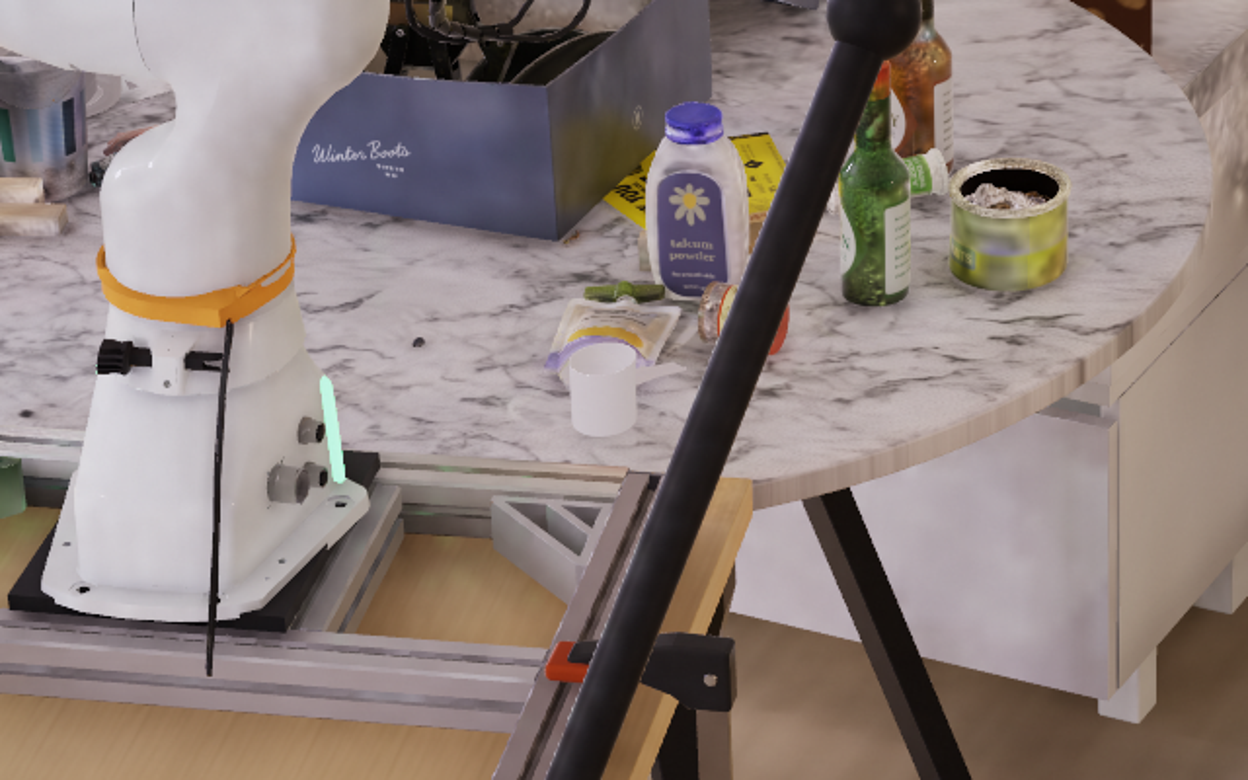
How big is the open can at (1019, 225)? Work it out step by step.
Real size: about 8.2 cm
Edge pixels: (949, 225), (1068, 225)
Apparent size = 1068 - 949 = 119 px
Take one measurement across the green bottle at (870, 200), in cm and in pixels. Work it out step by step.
Real size: about 4.9 cm
Edge pixels: (838, 200), (910, 200)
Apparent size = 910 - 838 = 72 px
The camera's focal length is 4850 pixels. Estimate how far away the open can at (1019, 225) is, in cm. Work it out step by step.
Depth = focal length * real size / apparent size = 4850 * 8.2 / 119 = 334.2 cm
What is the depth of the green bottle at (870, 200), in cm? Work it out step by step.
Depth = focal length * real size / apparent size = 4850 * 4.9 / 72 = 330.1 cm
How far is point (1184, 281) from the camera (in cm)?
340.1
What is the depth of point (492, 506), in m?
2.96
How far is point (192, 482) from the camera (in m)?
2.82
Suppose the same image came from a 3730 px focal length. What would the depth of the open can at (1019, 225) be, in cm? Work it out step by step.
Depth = focal length * real size / apparent size = 3730 * 8.2 / 119 = 257.0 cm
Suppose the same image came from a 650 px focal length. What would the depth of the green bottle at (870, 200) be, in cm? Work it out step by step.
Depth = focal length * real size / apparent size = 650 * 4.9 / 72 = 44.2 cm
